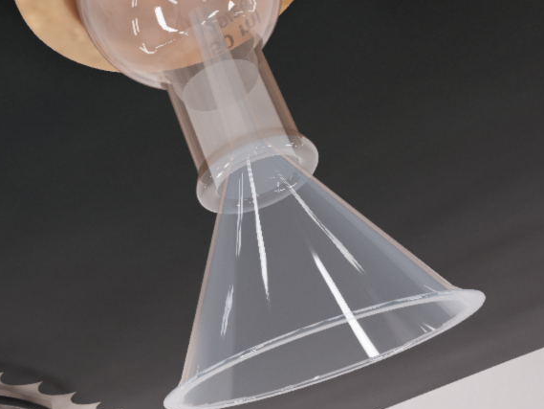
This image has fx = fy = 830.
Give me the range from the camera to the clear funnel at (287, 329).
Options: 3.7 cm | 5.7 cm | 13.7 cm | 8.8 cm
13.7 cm
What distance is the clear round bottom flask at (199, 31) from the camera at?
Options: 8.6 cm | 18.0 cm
18.0 cm
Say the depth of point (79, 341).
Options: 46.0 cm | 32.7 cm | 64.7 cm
46.0 cm
